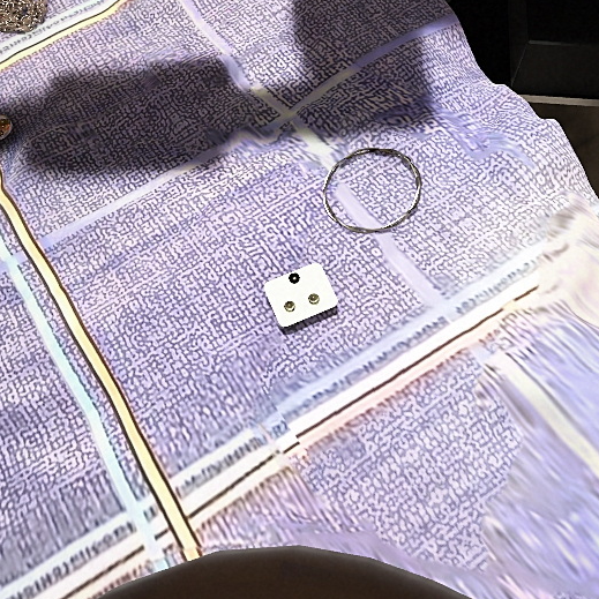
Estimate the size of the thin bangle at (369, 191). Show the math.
True span ≈ 5.1 cm
Opposite edges: (323, 191), (421, 191)
Span in the image = 421 - 323 = 98 px
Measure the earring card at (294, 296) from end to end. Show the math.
True span ≈ 3.0 cm
Opposite edges: (271, 306), (328, 282)
Span in the image = √((328 - 271)² + (306 - 282)²) = 62 px
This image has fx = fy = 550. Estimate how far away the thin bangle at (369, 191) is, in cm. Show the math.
Distance from the camera = focal length × true span / span in the image = 550 × 5.1 / 98 = 28.6 cm
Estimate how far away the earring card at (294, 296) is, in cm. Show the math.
Distance from the camera = focal length × true span / span in the image = 550 × 3.0 / 62 = 26.6 cm
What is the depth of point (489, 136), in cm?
29.6
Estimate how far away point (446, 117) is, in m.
0.305
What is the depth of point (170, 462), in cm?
23.9
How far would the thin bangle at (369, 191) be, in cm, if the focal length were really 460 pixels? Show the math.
Distance from the camera = focal length × true span / span in the image = 460 × 5.1 / 98 = 23.9 cm
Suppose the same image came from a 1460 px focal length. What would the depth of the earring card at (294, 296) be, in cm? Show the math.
Distance from the camera = focal length × true span / span in the image = 1460 × 3.0 / 62 = 70.6 cm
